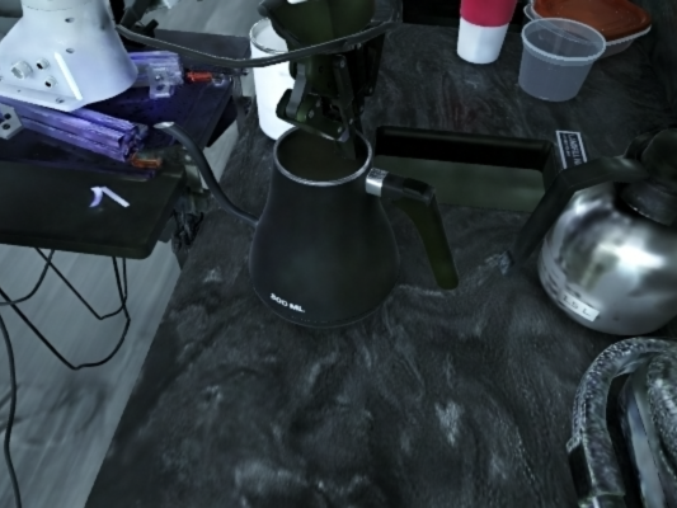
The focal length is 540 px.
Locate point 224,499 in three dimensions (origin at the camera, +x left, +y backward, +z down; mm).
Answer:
(89, -428, 192)

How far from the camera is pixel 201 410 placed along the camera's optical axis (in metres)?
0.476

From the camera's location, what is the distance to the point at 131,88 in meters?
1.000

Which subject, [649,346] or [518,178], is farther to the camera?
[518,178]

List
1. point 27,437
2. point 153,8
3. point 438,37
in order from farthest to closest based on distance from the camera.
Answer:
point 27,437, point 438,37, point 153,8

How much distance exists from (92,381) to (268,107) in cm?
106.9

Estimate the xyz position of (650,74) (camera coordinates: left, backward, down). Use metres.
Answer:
(-0.492, -0.839, -0.283)

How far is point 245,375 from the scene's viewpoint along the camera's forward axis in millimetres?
498

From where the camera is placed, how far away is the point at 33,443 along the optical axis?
1.332 meters

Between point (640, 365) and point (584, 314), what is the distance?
0.082 meters

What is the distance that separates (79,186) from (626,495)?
0.809m

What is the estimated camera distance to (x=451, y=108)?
0.773 m

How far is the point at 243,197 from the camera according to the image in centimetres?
65.0

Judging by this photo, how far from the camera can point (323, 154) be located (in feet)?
1.652

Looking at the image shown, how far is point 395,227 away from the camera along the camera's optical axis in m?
0.619

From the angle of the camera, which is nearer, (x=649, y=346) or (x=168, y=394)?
(x=649, y=346)

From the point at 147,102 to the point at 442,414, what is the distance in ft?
2.537
